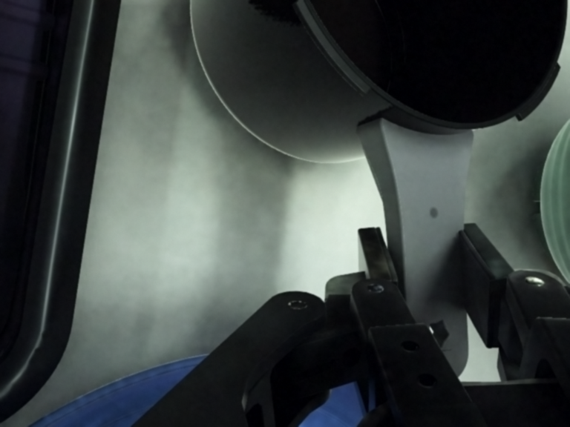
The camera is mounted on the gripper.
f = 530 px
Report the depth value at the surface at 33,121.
About 0.185m
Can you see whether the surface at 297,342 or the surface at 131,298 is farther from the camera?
The surface at 131,298
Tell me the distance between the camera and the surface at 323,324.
About 0.120m
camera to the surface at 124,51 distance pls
About 0.202m
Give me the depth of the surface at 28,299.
About 0.155m
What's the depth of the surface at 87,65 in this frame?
About 0.166m
